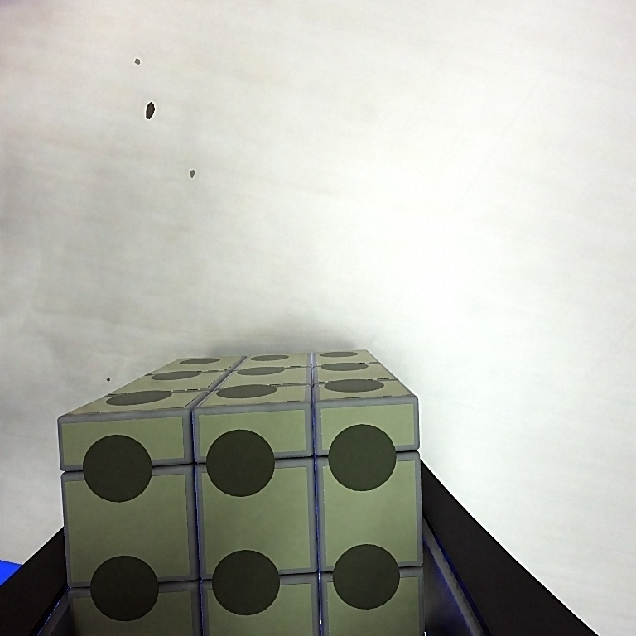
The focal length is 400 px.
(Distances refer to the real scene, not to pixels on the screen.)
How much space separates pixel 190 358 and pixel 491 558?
0.287 feet

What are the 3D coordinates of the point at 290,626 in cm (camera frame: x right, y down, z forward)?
(-0.4, 4.9, 6.4)

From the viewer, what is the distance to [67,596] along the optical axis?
6.4 cm

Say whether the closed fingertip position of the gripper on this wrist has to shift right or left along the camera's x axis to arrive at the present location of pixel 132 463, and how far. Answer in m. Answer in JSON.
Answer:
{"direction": "left", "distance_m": 0.017}

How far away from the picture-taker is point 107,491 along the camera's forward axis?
62mm

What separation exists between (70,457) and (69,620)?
0.026m

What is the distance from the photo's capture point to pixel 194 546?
6.3 cm

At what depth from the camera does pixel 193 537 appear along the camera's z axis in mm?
63

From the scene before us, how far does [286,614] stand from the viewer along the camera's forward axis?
0.064 metres

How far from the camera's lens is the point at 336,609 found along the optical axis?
64 mm

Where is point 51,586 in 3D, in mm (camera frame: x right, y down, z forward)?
(-43, 43, 64)

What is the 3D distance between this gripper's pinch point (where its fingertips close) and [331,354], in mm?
31

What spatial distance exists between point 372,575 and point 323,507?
0.013 metres

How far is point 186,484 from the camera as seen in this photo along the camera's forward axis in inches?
2.46

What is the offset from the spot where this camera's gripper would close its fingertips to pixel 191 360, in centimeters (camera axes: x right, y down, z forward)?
(-2.3, -2.5, 0.6)

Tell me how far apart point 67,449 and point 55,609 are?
25 millimetres

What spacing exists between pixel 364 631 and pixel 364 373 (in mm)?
43

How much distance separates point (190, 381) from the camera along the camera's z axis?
8.4 cm

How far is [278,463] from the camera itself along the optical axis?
2.47 inches

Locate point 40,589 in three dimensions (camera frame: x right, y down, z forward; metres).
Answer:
(-0.044, 0.043, 0.064)
